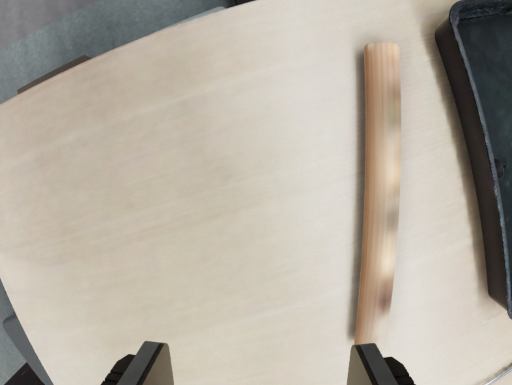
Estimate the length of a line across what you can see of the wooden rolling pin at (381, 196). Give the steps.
Physical span ≈ 2.6 cm
Opposite edges: (364, 196), (399, 197)
Apparent span = √((399 - 364)² + (197 - 196)²) = 35 px
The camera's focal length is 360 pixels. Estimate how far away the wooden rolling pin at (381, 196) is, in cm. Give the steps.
Distance from the camera = focal length × physical span / apparent span = 360 × 2.6 / 35 = 26.7 cm
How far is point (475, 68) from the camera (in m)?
0.26
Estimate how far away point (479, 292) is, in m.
0.28
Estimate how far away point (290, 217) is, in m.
0.27
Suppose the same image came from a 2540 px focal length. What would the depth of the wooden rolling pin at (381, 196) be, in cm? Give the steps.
Distance from the camera = focal length × physical span / apparent span = 2540 × 2.6 / 35 = 188.7 cm
